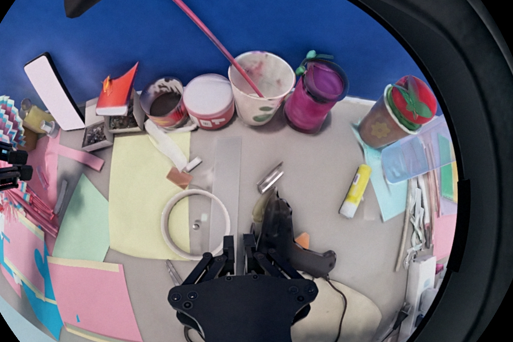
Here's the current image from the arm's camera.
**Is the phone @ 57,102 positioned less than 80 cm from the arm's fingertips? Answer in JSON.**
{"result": true}

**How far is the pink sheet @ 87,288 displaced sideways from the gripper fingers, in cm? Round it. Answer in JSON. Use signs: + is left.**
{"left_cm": 24}

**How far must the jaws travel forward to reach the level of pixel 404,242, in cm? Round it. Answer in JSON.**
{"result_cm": 2}

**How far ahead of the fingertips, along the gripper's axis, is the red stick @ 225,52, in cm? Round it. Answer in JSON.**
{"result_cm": 8}

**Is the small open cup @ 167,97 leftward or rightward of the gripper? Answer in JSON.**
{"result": "left"}

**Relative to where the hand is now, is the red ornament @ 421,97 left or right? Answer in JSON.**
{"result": "right"}

